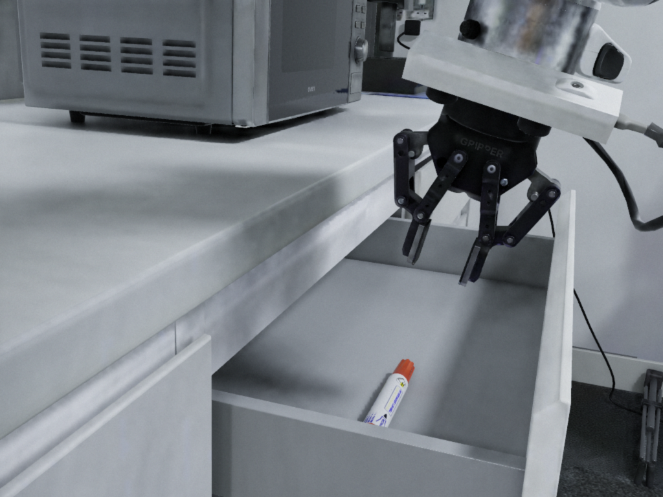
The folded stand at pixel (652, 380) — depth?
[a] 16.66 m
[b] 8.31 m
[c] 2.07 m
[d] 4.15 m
[c]
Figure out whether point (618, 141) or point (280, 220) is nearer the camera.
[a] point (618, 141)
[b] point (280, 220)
[b]
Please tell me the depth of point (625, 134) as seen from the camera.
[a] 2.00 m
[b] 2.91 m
[a]
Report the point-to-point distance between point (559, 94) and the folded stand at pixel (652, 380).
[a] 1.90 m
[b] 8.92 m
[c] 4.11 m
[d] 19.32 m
[a]
